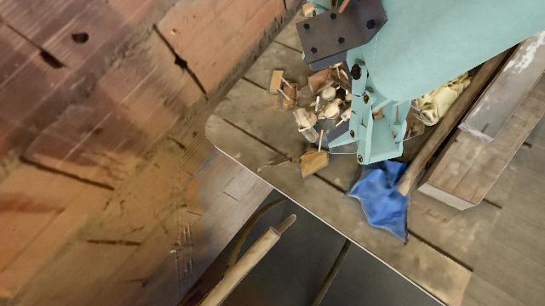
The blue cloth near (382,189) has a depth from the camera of 37.8 centimeters.
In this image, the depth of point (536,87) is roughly 36.0 centimeters.
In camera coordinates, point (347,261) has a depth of 113.3 centimeters.
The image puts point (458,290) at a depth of 32.9 centimeters.
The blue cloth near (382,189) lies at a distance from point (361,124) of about 23.8 centimeters.
